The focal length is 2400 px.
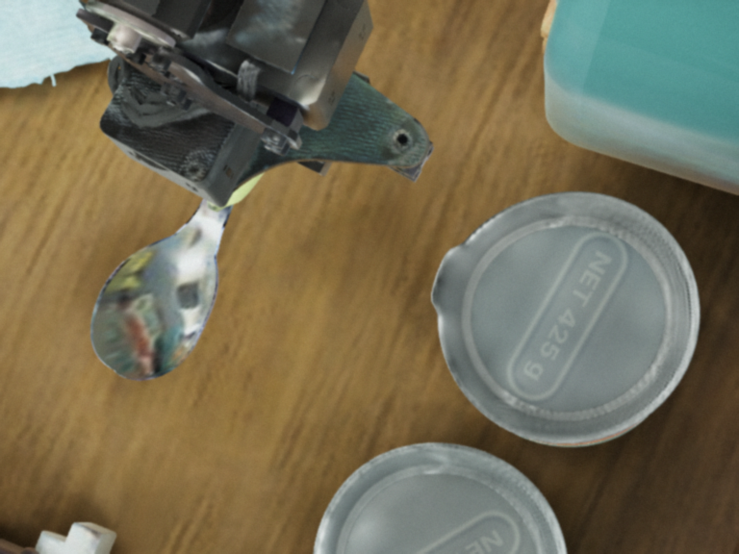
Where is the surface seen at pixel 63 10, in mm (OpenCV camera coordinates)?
(-91, -80, 715)

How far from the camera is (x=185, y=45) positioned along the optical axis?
520mm

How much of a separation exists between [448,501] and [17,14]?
0.200 meters

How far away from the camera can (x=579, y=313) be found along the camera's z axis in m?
0.621

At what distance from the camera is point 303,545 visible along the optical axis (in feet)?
2.289

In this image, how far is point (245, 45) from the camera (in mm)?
518

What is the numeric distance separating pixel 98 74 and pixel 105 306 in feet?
0.312

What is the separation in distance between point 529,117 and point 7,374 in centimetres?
17.2

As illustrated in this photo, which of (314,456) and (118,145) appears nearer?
(118,145)

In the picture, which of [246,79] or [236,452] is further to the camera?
[236,452]

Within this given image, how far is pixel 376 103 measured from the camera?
59.9 cm

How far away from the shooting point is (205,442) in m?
0.703

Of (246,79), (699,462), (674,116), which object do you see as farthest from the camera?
(699,462)

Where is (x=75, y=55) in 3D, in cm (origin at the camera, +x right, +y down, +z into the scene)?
(-8.7, -6.6, 71.3)

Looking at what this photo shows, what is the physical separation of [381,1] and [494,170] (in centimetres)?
6.1

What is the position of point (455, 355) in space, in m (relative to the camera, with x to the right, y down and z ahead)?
(0.022, 0.020, 0.618)

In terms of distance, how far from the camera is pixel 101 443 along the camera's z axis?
706 mm

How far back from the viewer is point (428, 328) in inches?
27.63

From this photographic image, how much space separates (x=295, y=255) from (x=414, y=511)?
0.098m

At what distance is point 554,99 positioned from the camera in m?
0.613

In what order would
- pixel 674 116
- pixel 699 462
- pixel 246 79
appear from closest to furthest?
pixel 246 79, pixel 674 116, pixel 699 462

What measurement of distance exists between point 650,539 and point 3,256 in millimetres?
208

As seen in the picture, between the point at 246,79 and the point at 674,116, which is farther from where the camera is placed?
the point at 674,116
